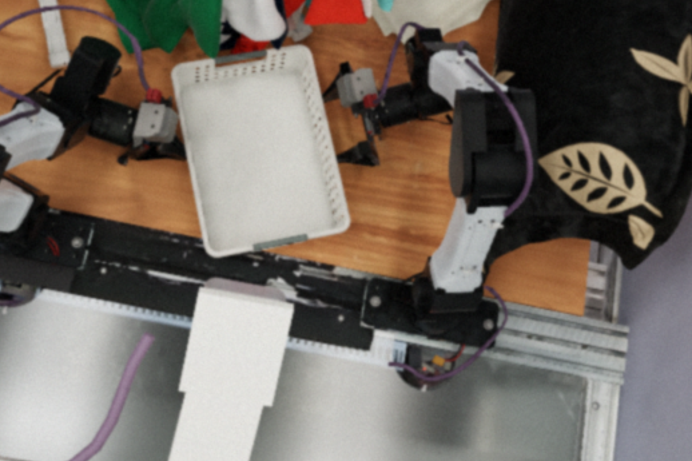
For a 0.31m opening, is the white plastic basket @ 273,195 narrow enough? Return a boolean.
True
